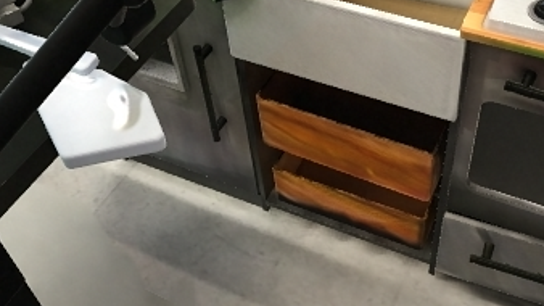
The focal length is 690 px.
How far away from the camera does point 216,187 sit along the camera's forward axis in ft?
4.554

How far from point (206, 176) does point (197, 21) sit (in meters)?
0.410

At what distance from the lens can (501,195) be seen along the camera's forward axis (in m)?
1.006

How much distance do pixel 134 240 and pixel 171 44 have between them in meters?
0.435

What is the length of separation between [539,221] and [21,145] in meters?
0.747

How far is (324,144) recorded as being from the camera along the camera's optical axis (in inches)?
43.34

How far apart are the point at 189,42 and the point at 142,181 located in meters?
0.444

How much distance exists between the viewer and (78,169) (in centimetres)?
147.0

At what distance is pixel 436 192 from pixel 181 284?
0.493 m

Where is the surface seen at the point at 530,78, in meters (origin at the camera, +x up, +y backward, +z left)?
(0.090, -0.806, -0.310)

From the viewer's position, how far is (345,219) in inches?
49.42

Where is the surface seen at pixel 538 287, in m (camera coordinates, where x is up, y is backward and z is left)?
(-0.215, -1.101, -0.429)

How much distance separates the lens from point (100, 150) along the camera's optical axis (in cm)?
49.5

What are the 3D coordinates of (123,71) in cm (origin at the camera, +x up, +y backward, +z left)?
(7.3, -61.2, 13.1)

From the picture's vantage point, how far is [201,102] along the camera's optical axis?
1.183m

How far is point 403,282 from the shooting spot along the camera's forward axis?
4.027ft

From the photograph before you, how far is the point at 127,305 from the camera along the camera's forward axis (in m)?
1.253

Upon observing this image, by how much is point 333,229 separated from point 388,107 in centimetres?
25.0
